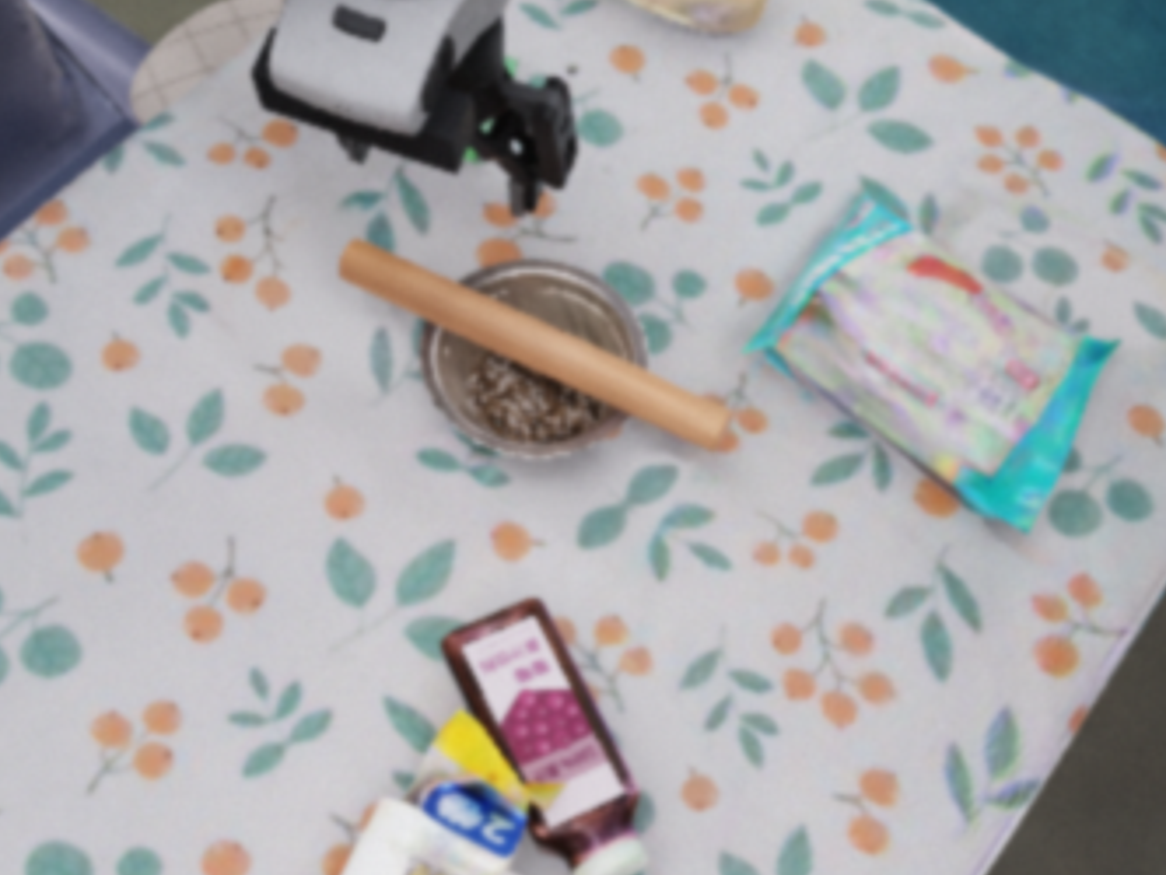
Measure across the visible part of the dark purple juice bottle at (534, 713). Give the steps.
Real size ≈ 14.5 cm
Edges: (486, 616), (603, 850)
Size in pixels = √((603 − 486)² + (850 − 616)²) = 262 px
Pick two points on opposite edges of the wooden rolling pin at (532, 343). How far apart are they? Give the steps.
Real size ≈ 24.2 cm
Edges: (343, 255), (724, 432)
Size in pixels = √((724 − 343)² + (432 − 255)²) = 420 px
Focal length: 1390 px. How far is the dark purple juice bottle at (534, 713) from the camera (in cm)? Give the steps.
Distance from the camera = focal length × real size ÷ size in pixels = 1390 × 14.5 ÷ 262 = 76.9 cm
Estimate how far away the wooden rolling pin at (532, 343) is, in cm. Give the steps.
Distance from the camera = focal length × real size ÷ size in pixels = 1390 × 24.2 ÷ 420 = 80.1 cm
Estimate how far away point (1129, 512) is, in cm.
89.6
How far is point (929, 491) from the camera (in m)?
0.881
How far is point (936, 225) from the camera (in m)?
0.954
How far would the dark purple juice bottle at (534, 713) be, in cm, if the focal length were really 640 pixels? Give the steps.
Distance from the camera = focal length × real size ÷ size in pixels = 640 × 14.5 ÷ 262 = 35.4 cm
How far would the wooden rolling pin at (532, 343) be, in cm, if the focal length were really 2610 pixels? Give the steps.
Distance from the camera = focal length × real size ÷ size in pixels = 2610 × 24.2 ÷ 420 = 150.4 cm
